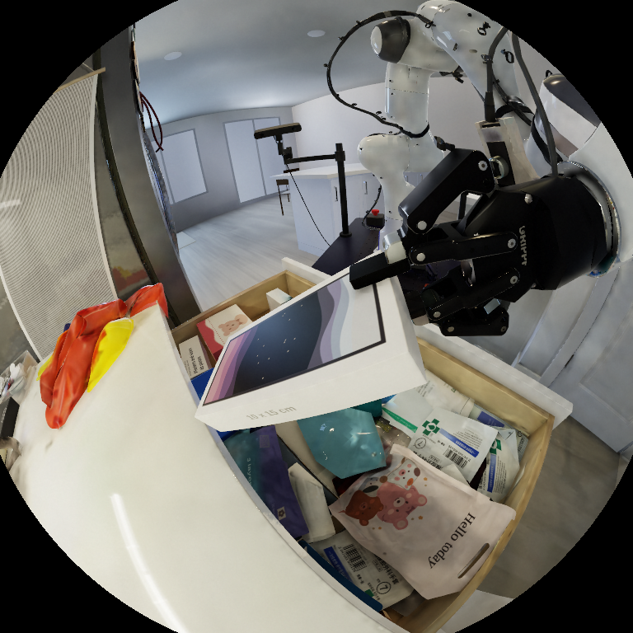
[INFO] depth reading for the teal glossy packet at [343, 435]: 31.6 cm.
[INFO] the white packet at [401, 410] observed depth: 35.2 cm.
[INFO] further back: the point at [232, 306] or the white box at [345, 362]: The point at [232, 306].
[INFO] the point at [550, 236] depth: 8.1 cm.
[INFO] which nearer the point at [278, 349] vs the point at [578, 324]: The point at [278, 349].
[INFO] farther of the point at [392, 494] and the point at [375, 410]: The point at [375, 410].
